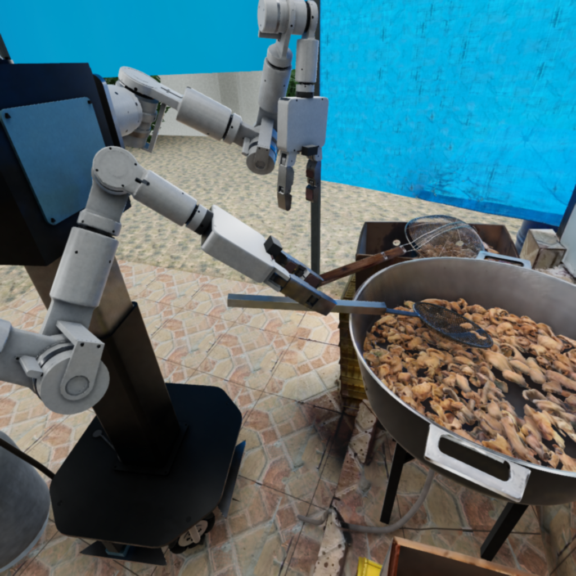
the long grey metal utensil @ [343, 306] depth from viewpoint: 76.2 centimeters.
estimated depth of the wire skimmer @ [361, 265]: 104.4 centimeters.
pixel [43, 201] depth value: 55.8 centimeters.
camera range to pixel [284, 258]: 73.3 centimeters.
estimated depth of pixel [457, 300]: 99.8 centimeters.
foreground pick, pixel [230, 421] vs pixel [129, 488]: Pixel [129, 488].
